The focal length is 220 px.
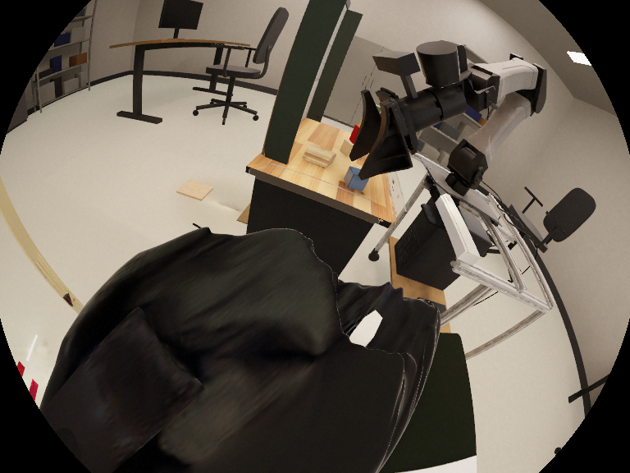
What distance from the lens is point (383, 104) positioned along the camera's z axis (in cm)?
22.9

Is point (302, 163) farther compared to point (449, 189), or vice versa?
point (449, 189)

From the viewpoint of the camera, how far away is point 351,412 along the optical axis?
0.428 ft

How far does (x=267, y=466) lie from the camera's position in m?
0.092

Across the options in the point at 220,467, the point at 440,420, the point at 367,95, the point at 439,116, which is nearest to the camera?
the point at 220,467

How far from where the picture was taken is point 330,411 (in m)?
0.129

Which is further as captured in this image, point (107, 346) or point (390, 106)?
point (390, 106)

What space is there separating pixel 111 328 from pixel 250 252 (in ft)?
0.498

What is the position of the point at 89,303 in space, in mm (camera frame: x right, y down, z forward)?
(-224, 66, 135)

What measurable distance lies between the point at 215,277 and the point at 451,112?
0.366 meters

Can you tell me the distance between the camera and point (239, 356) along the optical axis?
140 millimetres

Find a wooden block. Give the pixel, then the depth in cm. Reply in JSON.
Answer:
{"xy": [321, 159], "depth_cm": 38.5}

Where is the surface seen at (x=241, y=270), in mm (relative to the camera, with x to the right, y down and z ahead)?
(-65, 30, 191)

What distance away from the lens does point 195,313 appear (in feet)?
0.530

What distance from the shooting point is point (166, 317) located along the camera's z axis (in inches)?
5.97

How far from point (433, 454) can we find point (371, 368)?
0.576 ft

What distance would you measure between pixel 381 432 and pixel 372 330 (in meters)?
0.096

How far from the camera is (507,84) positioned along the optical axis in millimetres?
225
